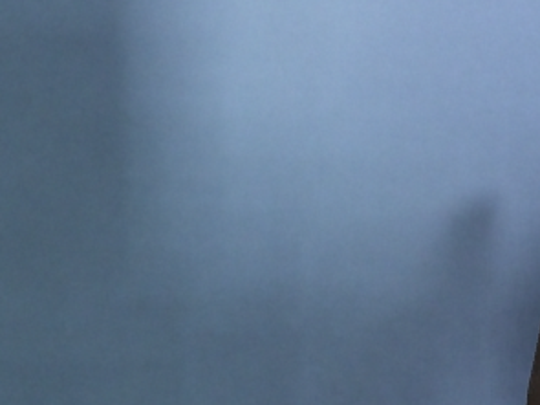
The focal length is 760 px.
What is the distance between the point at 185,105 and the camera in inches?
3.45

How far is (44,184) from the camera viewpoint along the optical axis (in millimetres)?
88

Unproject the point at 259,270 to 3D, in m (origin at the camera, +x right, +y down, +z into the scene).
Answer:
(-0.001, 0.009, 0.095)

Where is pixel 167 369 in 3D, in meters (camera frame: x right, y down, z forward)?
(-0.013, 0.022, 0.097)

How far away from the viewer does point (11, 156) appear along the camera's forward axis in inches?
3.40

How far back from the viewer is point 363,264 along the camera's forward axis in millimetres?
96

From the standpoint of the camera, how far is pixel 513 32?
91mm

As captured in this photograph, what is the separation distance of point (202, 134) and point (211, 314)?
0.075ft

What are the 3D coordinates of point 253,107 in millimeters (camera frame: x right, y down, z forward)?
(-2, -11, 89)

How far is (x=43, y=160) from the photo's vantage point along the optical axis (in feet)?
0.286

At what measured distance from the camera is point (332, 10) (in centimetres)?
8.7

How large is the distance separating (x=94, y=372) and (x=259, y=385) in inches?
0.85

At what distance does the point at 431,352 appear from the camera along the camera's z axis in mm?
101

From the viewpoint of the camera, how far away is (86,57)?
0.278ft
